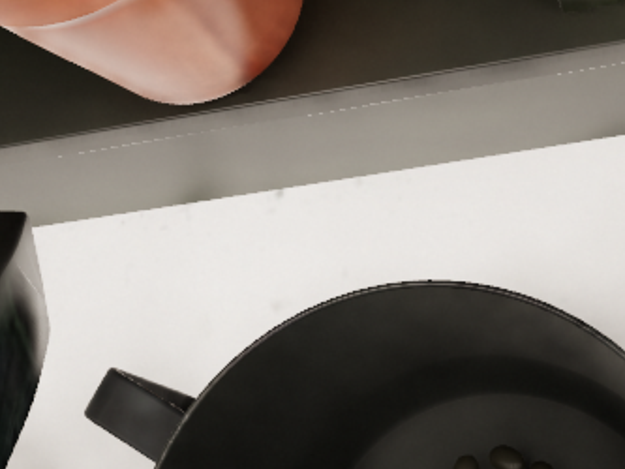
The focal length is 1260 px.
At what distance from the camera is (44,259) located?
15.99 inches

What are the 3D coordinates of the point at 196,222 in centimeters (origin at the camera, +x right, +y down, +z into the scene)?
(-3.6, -0.4, 39.2)

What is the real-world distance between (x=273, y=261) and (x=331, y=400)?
2.62 inches

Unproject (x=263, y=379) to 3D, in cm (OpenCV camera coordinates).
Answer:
(-1.1, 3.3, 29.2)

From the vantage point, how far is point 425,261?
0.363 metres

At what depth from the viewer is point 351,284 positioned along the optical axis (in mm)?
369

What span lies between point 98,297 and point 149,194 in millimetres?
37

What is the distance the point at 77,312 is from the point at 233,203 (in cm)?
5.9

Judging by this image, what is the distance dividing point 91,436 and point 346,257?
93 millimetres

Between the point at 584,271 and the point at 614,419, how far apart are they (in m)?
0.043

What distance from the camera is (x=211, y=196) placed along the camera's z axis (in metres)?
0.388

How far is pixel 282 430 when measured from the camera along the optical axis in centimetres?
31.7

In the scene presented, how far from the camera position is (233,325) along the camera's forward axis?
0.378 metres

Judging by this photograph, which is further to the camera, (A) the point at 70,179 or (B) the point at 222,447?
(A) the point at 70,179

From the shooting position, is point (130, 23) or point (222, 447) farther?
point (222, 447)

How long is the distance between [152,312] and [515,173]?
0.384 ft

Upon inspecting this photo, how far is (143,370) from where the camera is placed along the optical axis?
38.4cm

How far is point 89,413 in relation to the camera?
29.5 cm

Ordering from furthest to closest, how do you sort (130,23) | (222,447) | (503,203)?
(503,203) > (222,447) > (130,23)

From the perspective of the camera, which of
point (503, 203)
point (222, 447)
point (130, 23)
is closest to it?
point (130, 23)

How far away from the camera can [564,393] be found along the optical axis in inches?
13.09

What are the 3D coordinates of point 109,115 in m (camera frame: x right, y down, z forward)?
(-0.050, -0.030, 0.319)
